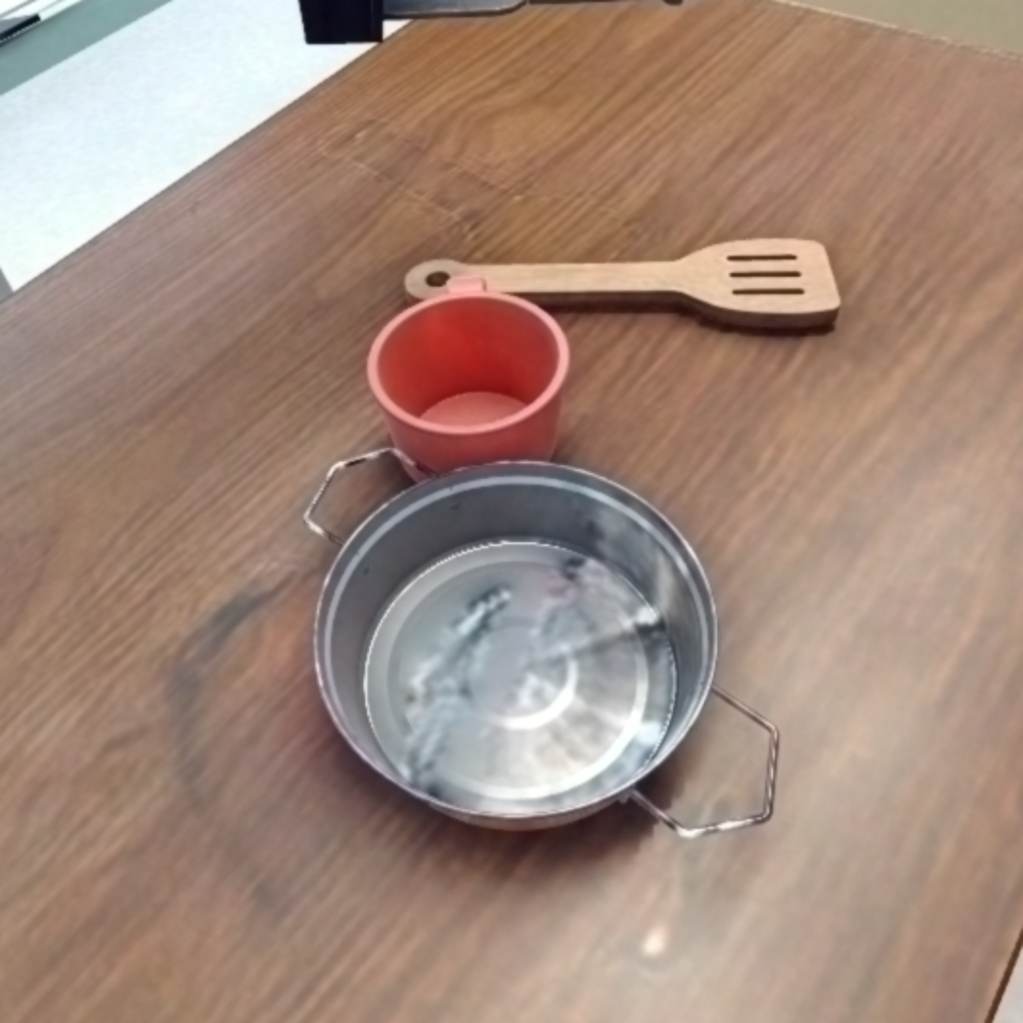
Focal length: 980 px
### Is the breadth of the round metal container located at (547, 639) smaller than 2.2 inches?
no

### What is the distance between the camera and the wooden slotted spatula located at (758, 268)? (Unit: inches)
13.8 inches

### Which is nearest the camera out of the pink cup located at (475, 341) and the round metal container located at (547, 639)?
the round metal container

